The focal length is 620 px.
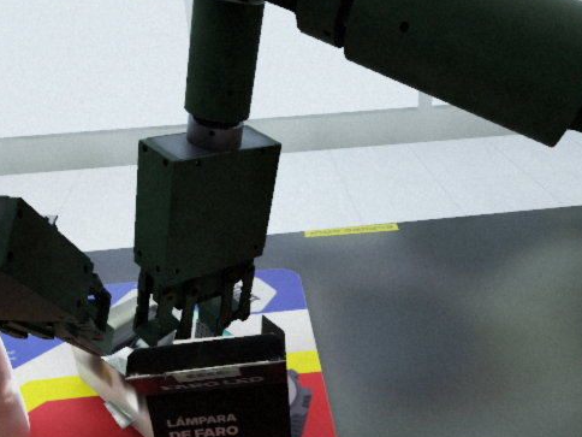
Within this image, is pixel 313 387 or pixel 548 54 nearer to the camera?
pixel 548 54

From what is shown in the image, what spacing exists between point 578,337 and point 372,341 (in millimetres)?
203

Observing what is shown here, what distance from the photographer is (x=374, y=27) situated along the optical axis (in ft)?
0.929

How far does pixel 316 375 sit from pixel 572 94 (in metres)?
0.372

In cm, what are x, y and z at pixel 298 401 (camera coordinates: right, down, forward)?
(0.7, 16.0, 53.1)

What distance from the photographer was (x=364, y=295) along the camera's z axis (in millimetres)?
681

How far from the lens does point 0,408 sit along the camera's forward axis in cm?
45.7

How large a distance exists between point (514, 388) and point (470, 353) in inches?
2.25

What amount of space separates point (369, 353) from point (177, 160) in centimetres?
30.2

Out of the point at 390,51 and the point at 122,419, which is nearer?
the point at 390,51

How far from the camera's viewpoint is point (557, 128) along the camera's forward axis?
27.1cm

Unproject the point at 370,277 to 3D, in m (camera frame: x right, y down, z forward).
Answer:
(0.094, 0.069, 0.715)

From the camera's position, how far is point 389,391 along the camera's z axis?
0.539 m

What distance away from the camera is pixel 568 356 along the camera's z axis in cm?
57.0

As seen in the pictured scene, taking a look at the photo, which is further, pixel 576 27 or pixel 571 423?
pixel 571 423

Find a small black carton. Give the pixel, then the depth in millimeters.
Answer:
(217, 415), 403 millimeters

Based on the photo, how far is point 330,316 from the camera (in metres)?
0.649

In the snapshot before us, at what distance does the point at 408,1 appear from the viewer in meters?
0.274
